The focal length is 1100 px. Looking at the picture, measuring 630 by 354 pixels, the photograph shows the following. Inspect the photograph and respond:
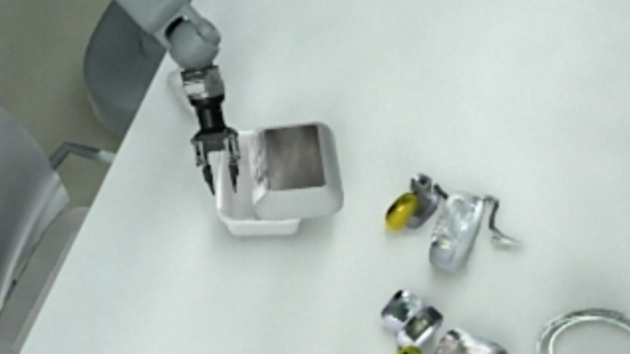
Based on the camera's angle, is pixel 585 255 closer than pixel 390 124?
Yes

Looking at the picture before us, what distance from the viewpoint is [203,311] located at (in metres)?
2.094

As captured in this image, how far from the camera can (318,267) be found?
7.044ft

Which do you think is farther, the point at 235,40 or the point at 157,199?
the point at 235,40

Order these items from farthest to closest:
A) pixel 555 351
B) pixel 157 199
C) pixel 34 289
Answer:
1. pixel 34 289
2. pixel 157 199
3. pixel 555 351

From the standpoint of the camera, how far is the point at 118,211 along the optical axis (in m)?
2.228

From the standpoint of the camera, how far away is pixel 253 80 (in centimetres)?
242.5

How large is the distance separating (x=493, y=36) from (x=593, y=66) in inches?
8.98

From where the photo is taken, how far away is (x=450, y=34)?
98.25 inches

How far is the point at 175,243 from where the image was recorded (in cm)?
218.2

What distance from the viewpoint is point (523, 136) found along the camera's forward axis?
2326 mm

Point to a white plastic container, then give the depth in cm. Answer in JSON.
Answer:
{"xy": [283, 179], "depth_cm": 210.2}

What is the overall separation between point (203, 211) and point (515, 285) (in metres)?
0.634

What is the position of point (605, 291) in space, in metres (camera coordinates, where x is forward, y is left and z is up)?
(2.109, -0.552, -0.218)

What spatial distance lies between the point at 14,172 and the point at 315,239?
2.164ft

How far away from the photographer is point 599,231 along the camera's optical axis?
218.7cm

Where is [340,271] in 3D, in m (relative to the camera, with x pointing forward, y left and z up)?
(2.141, -0.050, -0.183)

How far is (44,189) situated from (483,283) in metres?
0.982
